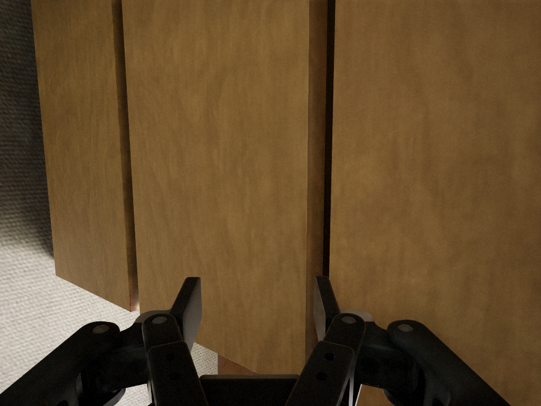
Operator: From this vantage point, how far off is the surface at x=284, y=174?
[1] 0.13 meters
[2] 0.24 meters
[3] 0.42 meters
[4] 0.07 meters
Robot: 2
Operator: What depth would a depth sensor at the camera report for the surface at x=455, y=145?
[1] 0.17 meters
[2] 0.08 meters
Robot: 1
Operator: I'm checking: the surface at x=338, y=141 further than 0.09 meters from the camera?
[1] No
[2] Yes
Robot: 2
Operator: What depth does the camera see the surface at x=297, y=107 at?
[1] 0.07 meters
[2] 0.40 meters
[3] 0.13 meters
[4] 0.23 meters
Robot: 4
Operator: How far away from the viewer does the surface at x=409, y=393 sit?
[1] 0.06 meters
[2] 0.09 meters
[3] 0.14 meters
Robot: 3
